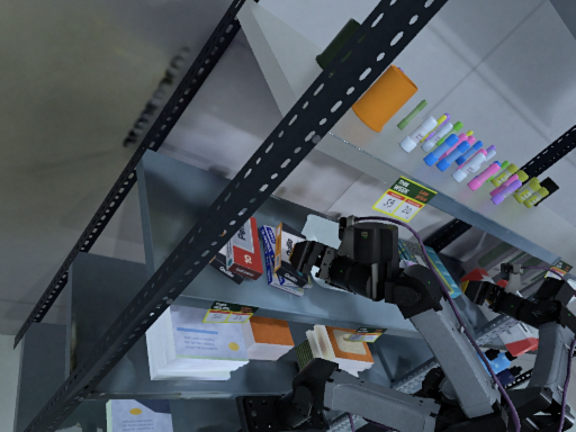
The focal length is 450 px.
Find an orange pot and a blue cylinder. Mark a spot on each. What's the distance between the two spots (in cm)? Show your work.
Orange pot: at (381, 106), depth: about 70.8 cm
Blue cylinder: at (439, 150), depth: about 81.0 cm
Offset across the image: about 13.7 cm
Depth offset = 81.0 - 70.8 = 10.2 cm
Straight-line distance = sqrt(offset across the image^2 + depth offset^2) = sqrt(13.7^2 + 10.2^2) = 17.1 cm
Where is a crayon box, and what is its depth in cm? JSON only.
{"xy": [271, 276], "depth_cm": 93.3}
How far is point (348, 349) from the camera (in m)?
1.375
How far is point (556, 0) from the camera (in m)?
0.938
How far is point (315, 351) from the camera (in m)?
1.369
